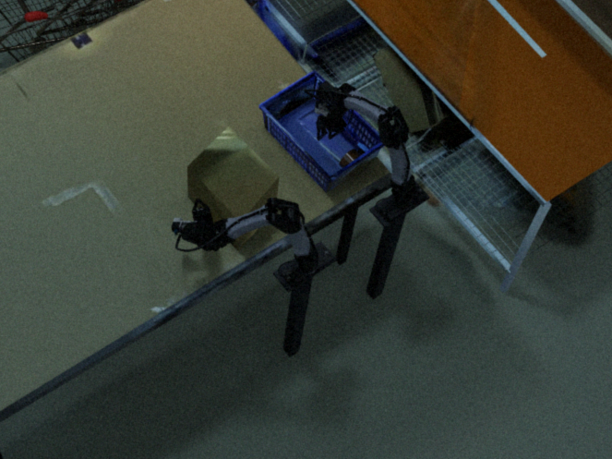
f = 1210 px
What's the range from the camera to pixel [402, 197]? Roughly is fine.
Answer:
Its depth is about 4.4 meters.
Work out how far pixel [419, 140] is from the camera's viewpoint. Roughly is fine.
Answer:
The depth is 5.3 meters.
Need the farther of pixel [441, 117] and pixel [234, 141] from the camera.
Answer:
I think pixel [441, 117].
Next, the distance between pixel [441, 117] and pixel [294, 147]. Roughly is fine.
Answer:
My estimate is 1.2 meters.
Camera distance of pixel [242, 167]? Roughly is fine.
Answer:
Its depth is about 4.4 meters.
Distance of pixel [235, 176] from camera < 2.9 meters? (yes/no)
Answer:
No.
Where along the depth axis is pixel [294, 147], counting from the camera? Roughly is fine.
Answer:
Roughly 4.6 meters.
